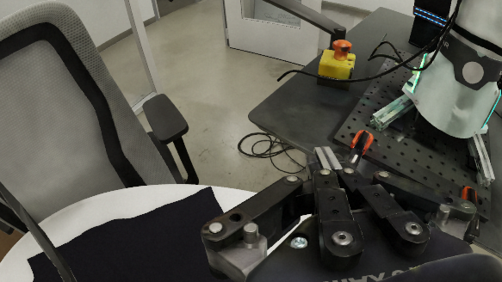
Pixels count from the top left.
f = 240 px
Sideways adjustment for the point at (467, 131)? -> right: 28.5 centimeters
Along the direction of approach, how far does the point at (467, 131) lie ahead of the tips? -> 13.2 centimeters
How far are the gripper fingertips from the point at (81, 267)? -> 38.2 centimeters
How far would my fingertips travel in a straight line to get to the point at (103, 260)? -> 34.3 centimeters
